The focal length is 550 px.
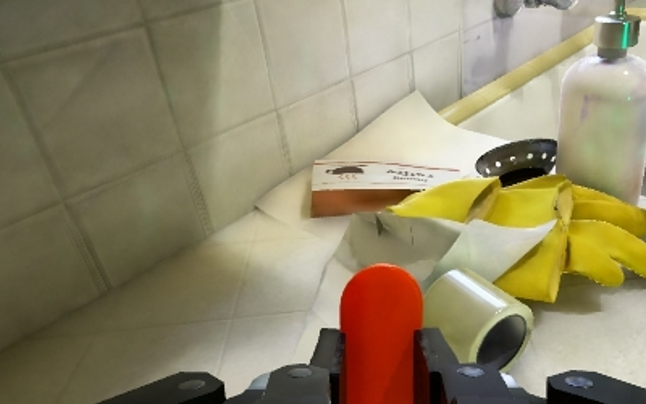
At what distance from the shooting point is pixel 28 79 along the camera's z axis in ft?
1.335

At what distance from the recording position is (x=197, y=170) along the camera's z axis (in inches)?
20.45

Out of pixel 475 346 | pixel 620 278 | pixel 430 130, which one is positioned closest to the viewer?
pixel 475 346

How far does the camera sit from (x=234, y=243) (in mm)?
528

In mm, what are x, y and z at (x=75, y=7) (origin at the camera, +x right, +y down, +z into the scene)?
(-175, -139, 415)

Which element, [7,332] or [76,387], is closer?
[76,387]

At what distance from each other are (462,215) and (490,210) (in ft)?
0.134

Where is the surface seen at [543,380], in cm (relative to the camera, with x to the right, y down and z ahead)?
(14.0, 11.3, 32.9)

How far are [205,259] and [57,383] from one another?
0.517 feet

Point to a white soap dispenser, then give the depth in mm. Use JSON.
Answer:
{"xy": [591, 115], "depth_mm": 420}

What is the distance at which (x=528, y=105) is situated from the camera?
0.866m

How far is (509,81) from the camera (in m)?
0.840

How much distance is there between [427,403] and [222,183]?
1.466ft

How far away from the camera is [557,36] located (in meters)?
0.951

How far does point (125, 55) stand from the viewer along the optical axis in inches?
17.63

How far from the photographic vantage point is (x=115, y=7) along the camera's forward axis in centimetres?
43.4

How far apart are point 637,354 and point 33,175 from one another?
442 millimetres

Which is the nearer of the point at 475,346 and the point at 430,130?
the point at 475,346
